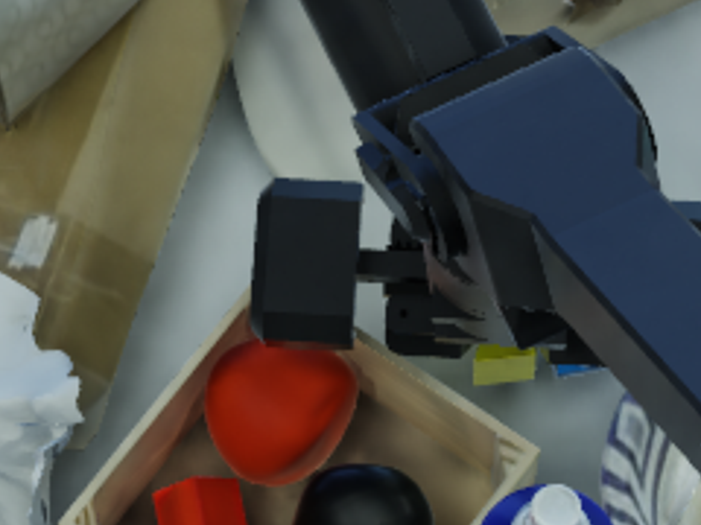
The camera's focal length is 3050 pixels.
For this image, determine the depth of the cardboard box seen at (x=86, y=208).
1.21 metres
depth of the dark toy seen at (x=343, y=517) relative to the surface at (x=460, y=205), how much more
0.22 metres
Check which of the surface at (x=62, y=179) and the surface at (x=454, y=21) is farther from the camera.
the surface at (x=62, y=179)
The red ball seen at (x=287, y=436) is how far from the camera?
1.18 metres
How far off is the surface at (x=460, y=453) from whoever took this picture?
1.22 metres
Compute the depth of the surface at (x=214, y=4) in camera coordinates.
1.26 metres
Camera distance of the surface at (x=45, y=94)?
1.23 metres
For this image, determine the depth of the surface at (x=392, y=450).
1.23 metres
